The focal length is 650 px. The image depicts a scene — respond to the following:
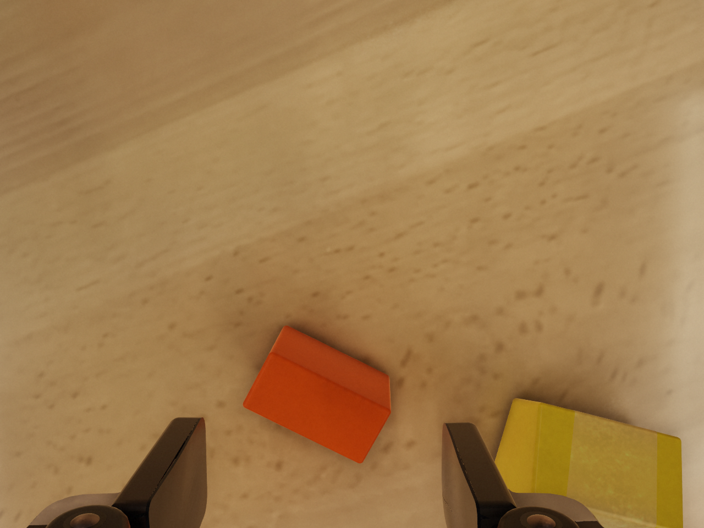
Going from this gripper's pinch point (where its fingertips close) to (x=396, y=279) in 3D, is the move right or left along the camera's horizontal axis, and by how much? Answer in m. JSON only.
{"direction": "right", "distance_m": 0.019}

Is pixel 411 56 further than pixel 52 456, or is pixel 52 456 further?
pixel 52 456

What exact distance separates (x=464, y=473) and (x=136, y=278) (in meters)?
0.13

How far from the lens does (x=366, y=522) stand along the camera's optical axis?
210mm

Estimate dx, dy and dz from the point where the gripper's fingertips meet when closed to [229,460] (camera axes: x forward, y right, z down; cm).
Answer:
(6.5, -3.4, 2.1)

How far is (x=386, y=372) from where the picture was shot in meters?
0.20

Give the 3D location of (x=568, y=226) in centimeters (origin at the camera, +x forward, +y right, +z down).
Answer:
(19.4, 6.5, -1.1)

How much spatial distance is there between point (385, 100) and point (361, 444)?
9.8 centimetres

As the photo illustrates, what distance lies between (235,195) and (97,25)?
63 millimetres

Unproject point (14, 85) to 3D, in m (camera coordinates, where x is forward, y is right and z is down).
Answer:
(0.194, -0.101, -0.053)

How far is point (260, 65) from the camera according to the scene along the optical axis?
0.19 meters

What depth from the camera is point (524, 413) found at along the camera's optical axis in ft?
0.61

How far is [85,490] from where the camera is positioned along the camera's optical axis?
0.693 feet

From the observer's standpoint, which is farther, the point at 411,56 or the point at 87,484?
the point at 87,484

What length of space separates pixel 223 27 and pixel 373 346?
0.10 metres

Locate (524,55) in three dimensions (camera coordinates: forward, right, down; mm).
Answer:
(188, 50, -60)

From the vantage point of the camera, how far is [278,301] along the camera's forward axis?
20.0cm

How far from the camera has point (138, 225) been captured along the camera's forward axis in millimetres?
198

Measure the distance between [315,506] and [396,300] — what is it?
0.238ft

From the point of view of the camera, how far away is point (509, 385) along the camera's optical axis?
20.2cm

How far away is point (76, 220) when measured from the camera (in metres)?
0.20

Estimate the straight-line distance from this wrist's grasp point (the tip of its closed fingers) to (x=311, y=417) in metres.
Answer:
0.03

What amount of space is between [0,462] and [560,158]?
0.20 meters

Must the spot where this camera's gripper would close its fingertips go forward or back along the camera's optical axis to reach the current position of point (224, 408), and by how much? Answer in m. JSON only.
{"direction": "forward", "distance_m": 0.063}
